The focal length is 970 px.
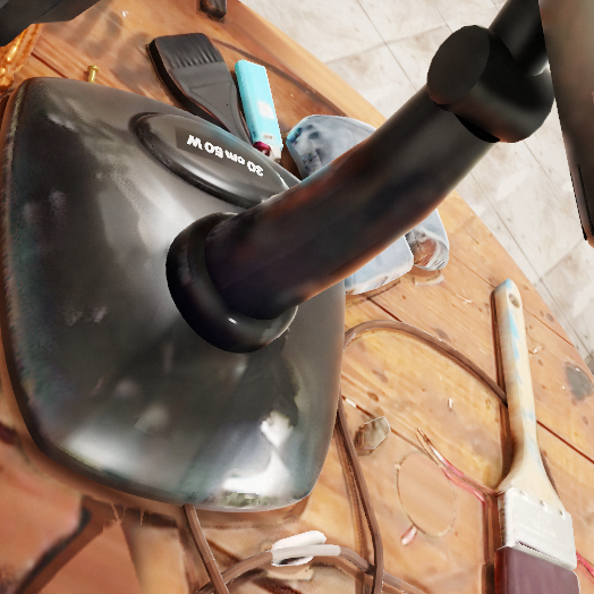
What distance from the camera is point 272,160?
61.0 centimetres

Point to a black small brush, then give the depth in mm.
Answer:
[206, 77], 619 mm

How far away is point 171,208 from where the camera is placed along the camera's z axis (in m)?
0.500

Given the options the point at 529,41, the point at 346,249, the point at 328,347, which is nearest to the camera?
the point at 529,41

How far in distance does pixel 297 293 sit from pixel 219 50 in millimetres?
253

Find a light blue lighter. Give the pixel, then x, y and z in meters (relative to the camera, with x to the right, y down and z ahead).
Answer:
[265,122], at (-0.020, -0.114, 0.629)

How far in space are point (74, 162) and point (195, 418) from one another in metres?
0.142

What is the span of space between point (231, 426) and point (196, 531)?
0.052m

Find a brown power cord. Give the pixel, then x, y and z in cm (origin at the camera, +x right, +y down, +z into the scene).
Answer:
(277, 554), at (-1.0, 13.0, 49.5)

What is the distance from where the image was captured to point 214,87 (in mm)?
619

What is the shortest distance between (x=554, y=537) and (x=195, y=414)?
28.2 centimetres

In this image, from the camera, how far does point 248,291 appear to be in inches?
18.03

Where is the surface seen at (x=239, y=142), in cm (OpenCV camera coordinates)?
(-3.4, -9.1, 56.9)

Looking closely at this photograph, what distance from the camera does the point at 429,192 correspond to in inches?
15.55

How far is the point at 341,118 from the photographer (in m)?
0.646

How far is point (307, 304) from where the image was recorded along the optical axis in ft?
1.779

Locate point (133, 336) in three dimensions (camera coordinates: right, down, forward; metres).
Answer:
(-0.077, 0.018, 0.458)

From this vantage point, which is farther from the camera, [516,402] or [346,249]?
[516,402]

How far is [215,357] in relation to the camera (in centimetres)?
48.0

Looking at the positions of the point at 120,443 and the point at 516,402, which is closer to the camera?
the point at 120,443
